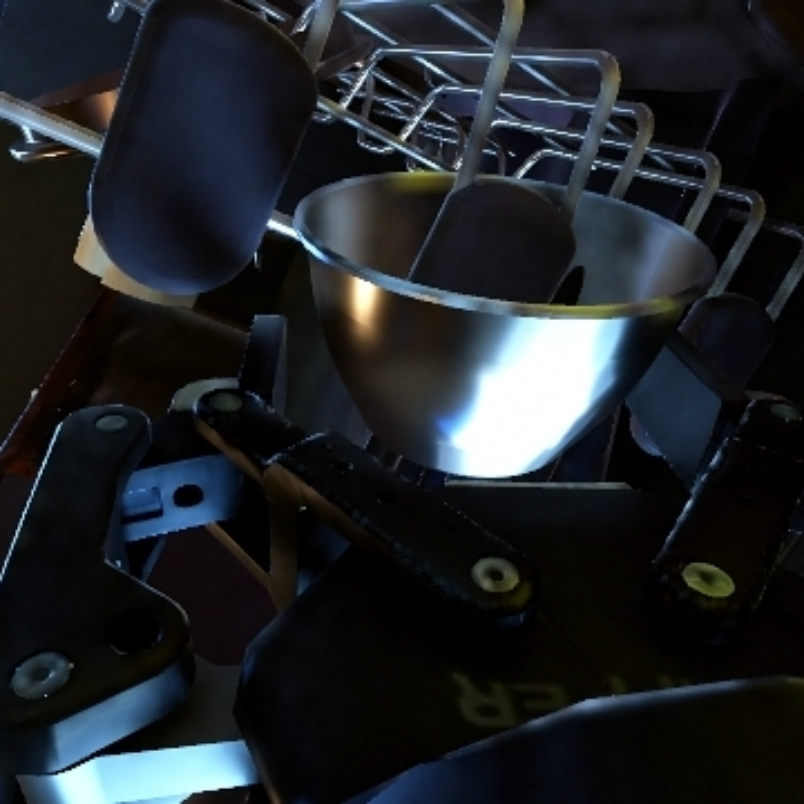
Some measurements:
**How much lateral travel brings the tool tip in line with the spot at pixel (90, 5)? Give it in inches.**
7 inches to the left

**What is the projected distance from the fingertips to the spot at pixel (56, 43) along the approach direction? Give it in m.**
0.29 meters

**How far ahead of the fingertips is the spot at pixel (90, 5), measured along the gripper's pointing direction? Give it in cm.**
30 centimeters

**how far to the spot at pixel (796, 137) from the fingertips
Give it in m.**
0.18 meters

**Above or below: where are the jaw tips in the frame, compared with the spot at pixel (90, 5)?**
below

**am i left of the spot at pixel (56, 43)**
no

